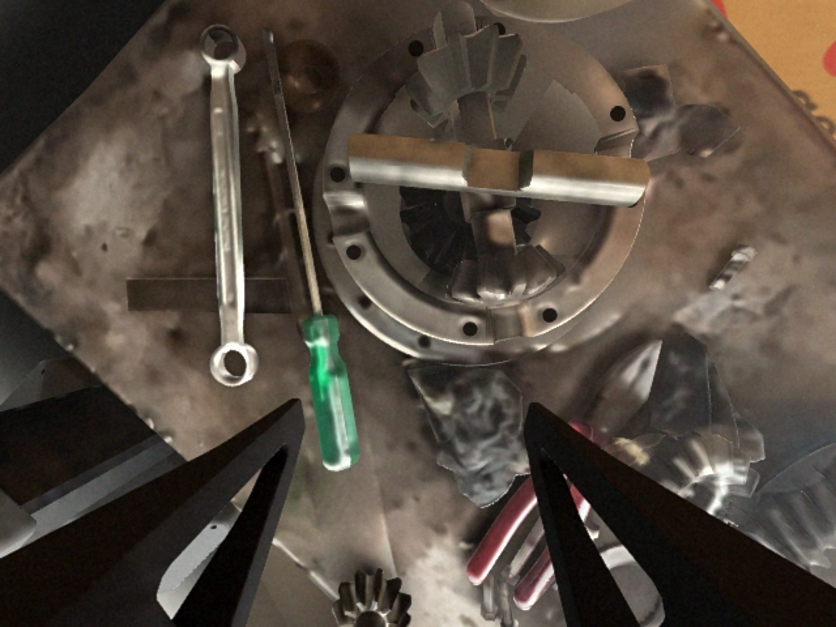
In the gripper's frame of reference, is the grey metal gear at (447,75) up or down from the jaws' axis, and how much in inches? Answer: 4.4 inches up
Along the approach direction, how far is the green screwdriver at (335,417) past the fingertips in inches? Answer: 3.0 inches
Estimate the straight-line distance from the gripper tips to the screw at (486,610). Answer in inches. Answer: 9.4 inches
